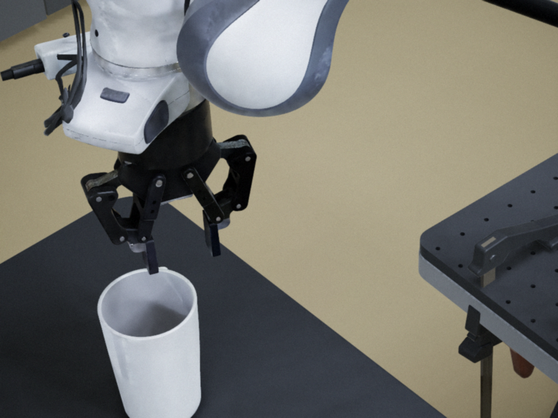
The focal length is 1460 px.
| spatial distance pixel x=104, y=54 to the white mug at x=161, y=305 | 0.31 m |
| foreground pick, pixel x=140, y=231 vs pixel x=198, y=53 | Pixel x=198, y=53 |
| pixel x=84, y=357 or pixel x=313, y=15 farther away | Pixel x=84, y=357 |
